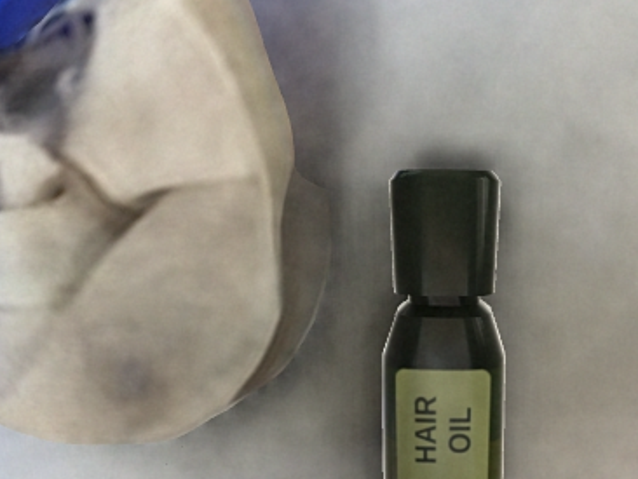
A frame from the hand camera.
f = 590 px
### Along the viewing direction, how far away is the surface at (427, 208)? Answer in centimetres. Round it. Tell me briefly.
Roughly 11 centimetres.

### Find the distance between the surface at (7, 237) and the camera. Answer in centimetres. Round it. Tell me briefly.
Roughly 13 centimetres.

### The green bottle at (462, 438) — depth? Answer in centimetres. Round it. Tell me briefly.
Around 11 centimetres.

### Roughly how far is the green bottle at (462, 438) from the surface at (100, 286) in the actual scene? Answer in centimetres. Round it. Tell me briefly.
Roughly 8 centimetres.

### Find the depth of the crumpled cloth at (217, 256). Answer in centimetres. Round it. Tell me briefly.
Depth: 11 centimetres.

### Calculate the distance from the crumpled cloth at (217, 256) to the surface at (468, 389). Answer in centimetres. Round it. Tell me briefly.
Roughly 5 centimetres in a straight line.

